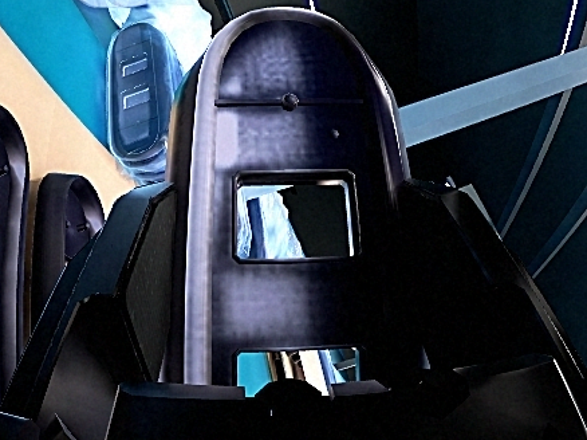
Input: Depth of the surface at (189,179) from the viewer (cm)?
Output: approximately 9.0 cm
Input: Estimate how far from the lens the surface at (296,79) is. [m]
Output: approximately 0.100 m
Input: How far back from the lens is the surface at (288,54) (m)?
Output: approximately 0.102 m
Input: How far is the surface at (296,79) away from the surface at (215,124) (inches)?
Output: approximately 0.9 in
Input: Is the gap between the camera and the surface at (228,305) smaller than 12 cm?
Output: yep
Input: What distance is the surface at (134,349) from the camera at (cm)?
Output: approximately 6.3 cm
